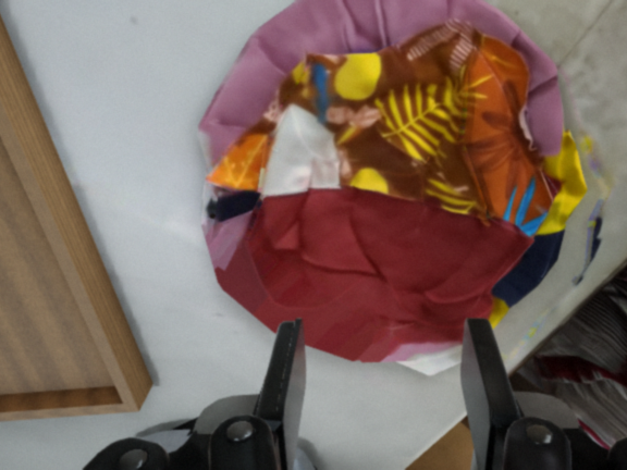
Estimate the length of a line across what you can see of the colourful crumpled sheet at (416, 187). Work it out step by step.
Actual size: about 20.6 cm
Edges: (203, 187), (586, 187)
Size in the image = 586 - 203 = 383 px
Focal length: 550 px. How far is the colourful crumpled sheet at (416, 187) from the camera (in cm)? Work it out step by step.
Depth = focal length * actual size / size in the image = 550 * 20.6 / 383 = 29.6 cm
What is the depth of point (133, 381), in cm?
35.2
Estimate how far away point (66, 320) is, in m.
0.34
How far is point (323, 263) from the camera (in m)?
0.31
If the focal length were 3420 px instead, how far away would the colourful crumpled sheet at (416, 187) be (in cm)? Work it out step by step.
Depth = focal length * actual size / size in the image = 3420 * 20.6 / 383 = 183.9 cm
